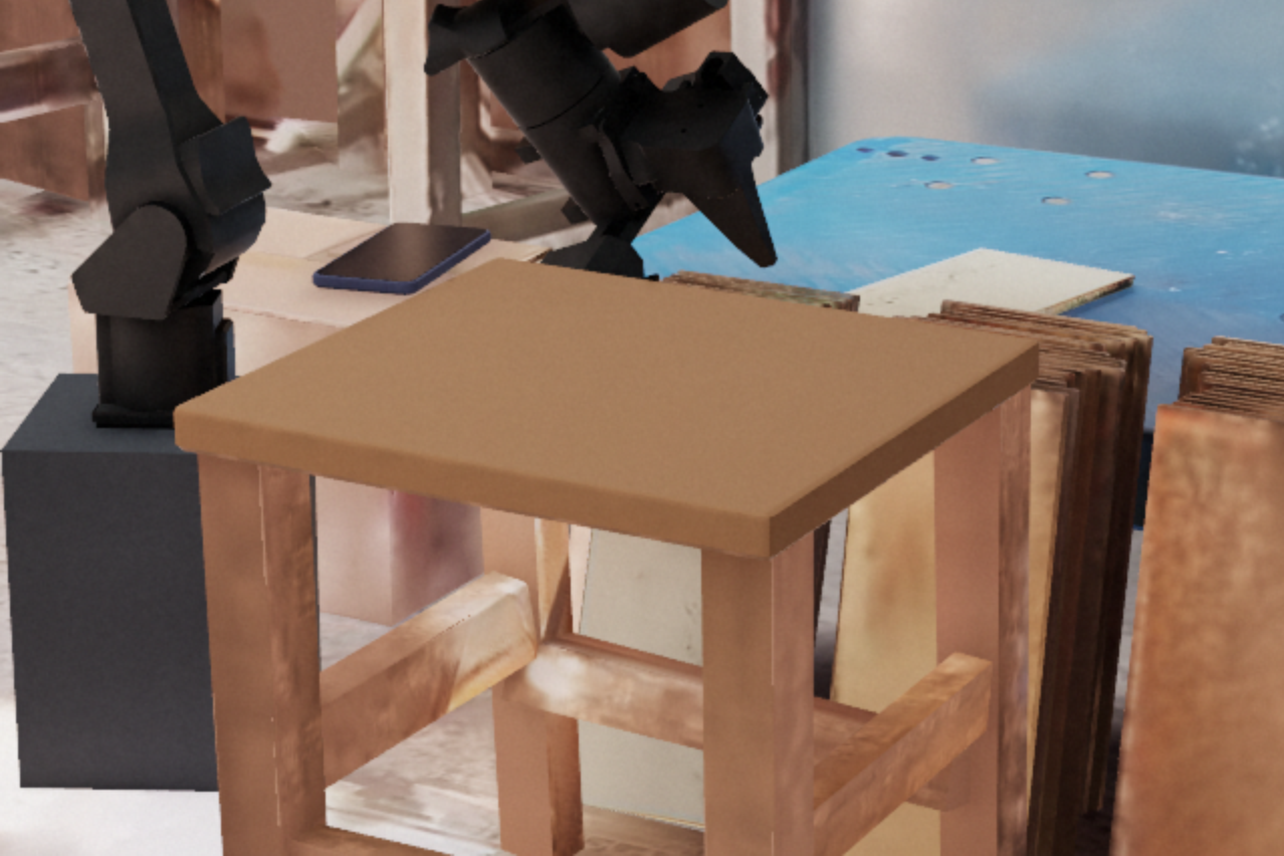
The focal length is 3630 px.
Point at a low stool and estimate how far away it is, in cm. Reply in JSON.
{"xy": [473, 358], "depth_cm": 160.6}
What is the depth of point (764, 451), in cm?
148.8
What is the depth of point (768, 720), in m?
1.46
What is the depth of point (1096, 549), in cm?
181.3
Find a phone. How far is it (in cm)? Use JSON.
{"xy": [384, 260], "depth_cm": 221.0}
